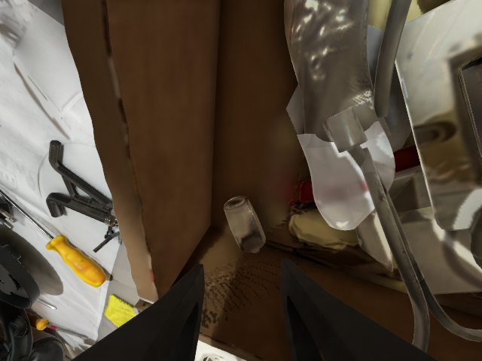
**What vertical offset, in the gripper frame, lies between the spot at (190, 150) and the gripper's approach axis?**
5.2 centimeters up

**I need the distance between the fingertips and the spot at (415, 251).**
Approx. 8.7 centimeters

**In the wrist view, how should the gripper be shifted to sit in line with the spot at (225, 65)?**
0.8 centimeters left, 9.0 centimeters up

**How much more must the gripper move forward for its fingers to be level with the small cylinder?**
Approx. 3.2 centimeters

